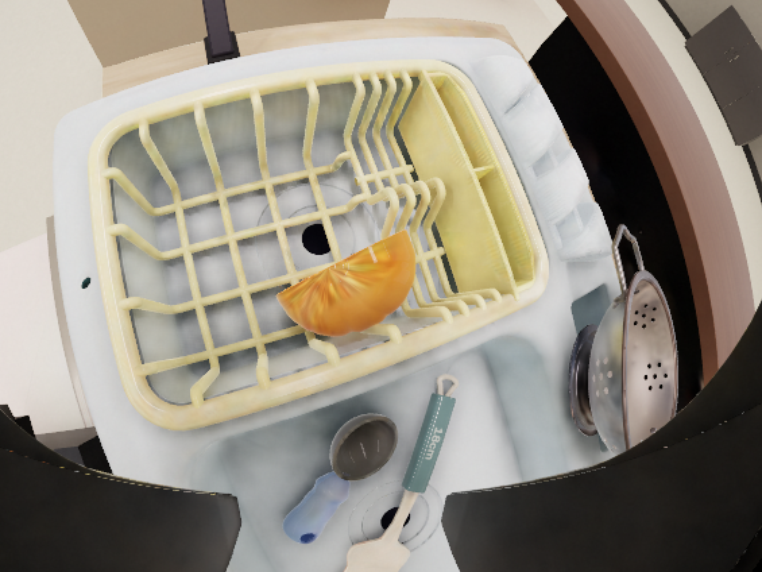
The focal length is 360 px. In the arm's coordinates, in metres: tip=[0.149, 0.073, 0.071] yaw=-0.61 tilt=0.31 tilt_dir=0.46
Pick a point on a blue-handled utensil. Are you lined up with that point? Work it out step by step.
Blue-handled utensil: at (370, 436)
Where the gripper would land: (309, 425)
Error right in the picture ≈ 0.032 m
Error up in the picture ≈ -0.008 m
Picture right, in the arm's axes = (cos(yaw), sin(yaw)) = (cos(-0.61), sin(-0.61)) = (0.820, -0.573)
Picture up, in the arm's axes = (-sin(yaw), cos(yaw)) = (0.573, 0.820)
Move = error right × picture right + error up × picture up = 0.032 × (0.820, -0.573) + (-0.008) × (0.573, 0.820) = (0.022, -0.025) m
Goal = tip + move = (0.149, 0.073) + (0.022, -0.025) = (0.171, 0.048) m
Distance to move = √(0.022² + (-0.025)²) = 0.033 m
Lined up (within 0.02 m)? 0.033 ≥ 0.02, so no
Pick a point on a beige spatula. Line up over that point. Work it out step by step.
Beige spatula: at (383, 551)
Where the gripper would land: (309, 425)
Error right in the picture ≈ 0.042 m
Error up in the picture ≈ -0.088 m
Picture right, in the arm's axes = (cos(yaw), sin(yaw)) = (cos(-0.61), sin(-0.61)) = (0.820, -0.573)
Picture up, in the arm's axes = (-sin(yaw), cos(yaw)) = (0.573, 0.820)
Move = error right × picture right + error up × picture up = 0.042 × (0.820, -0.573) + (-0.088) × (0.573, 0.820) = (-0.016, -0.096) m
Goal = tip + move = (0.149, 0.073) + (-0.016, -0.096) = (0.133, -0.023) m
Distance to move = √((-0.016)² + (-0.096)²) = 0.097 m
Lined up before the move (within 0.02 m)? 0.097 ≥ 0.02, so no
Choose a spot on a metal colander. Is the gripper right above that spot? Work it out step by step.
Metal colander: at (625, 408)
Where the gripper would land: (309, 425)
Error right in the picture ≈ 0.104 m
Error up in the picture ≈ 0.017 m
Picture right, in the arm's axes = (cos(yaw), sin(yaw)) = (cos(-0.61), sin(-0.61)) = (0.820, -0.573)
Picture up, in the arm's axes = (-sin(yaw), cos(yaw)) = (0.573, 0.820)
Move = error right × picture right + error up × picture up = 0.104 × (0.820, -0.573) + 0.017 × (0.573, 0.820) = (0.095, -0.046) m
Goal = tip + move = (0.149, 0.073) + (0.095, -0.046) = (0.244, 0.027) m
Distance to move = √(0.095² + (-0.046)²) = 0.106 m
Lined up (within 0.02 m)? 0.106 ≥ 0.02, so no
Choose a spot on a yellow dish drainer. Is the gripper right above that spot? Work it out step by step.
Yellow dish drainer: at (483, 261)
Where the gripper would land: (309, 425)
Error right in the picture ≈ 0.073 m
Error up in the picture ≈ 0.080 m
Picture right, in the arm's axes = (cos(yaw), sin(yaw)) = (cos(-0.61), sin(-0.61)) = (0.820, -0.573)
Picture up, in the arm's axes = (-sin(yaw), cos(yaw)) = (0.573, 0.820)
Move = error right × picture right + error up × picture up = 0.073 × (0.820, -0.573) + 0.080 × (0.573, 0.820) = (0.106, 0.024) m
Goal = tip + move = (0.149, 0.073) + (0.106, 0.024) = (0.255, 0.097) m
Distance to move = √(0.106² + 0.024²) = 0.109 m
Lined up (within 0.02 m)? 0.109 ≥ 0.02, so no
